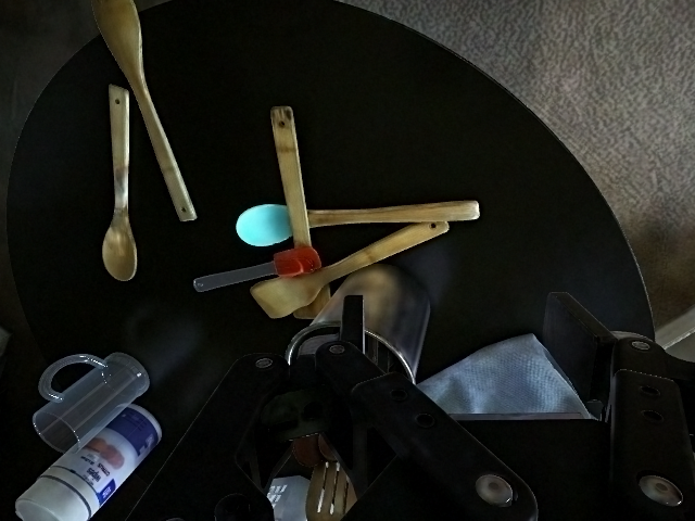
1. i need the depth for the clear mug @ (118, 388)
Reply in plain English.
The clear mug @ (118, 388) lies at roughly 76 cm from the camera.
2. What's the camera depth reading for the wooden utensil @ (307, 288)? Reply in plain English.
The camera depth at the wooden utensil @ (307, 288) is 60 cm.
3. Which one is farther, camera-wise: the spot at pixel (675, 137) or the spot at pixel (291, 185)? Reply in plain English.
Of the spot at pixel (675, 137) and the spot at pixel (291, 185), the one with the larger depth is the spot at pixel (675, 137).
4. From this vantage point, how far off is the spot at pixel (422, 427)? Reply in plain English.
Along the camera's viewing axis, the spot at pixel (422, 427) is 8 cm out.
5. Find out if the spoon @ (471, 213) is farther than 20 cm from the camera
Yes
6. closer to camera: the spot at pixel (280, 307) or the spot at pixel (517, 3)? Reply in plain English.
In the depth comparison of the spot at pixel (280, 307) and the spot at pixel (517, 3), the closer one is the spot at pixel (280, 307).
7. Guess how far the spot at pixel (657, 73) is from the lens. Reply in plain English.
The z-distance from the camera to the spot at pixel (657, 73) is 98 cm.
